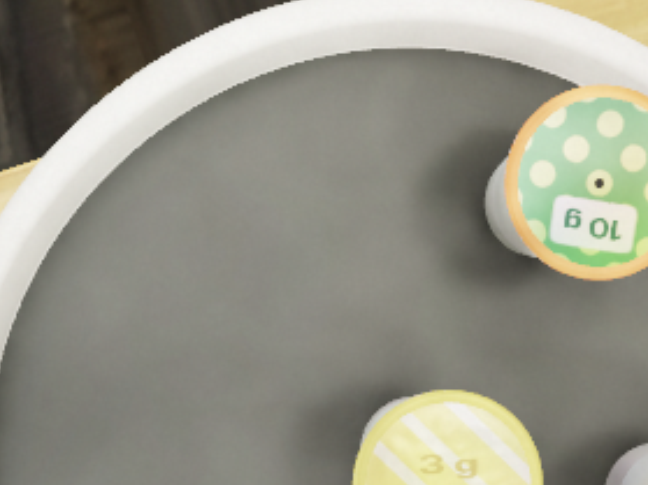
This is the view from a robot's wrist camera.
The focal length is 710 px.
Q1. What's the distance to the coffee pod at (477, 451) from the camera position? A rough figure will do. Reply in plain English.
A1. That's 19 cm.

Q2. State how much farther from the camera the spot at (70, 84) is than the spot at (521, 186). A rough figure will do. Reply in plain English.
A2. Roughly 95 cm farther from the camera.

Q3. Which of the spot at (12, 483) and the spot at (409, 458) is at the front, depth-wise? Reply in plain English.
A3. I'd say the spot at (409, 458).

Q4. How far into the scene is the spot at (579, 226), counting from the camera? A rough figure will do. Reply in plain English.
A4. Approximately 19 cm.

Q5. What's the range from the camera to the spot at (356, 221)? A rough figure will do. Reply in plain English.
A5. Its depth is about 23 cm.

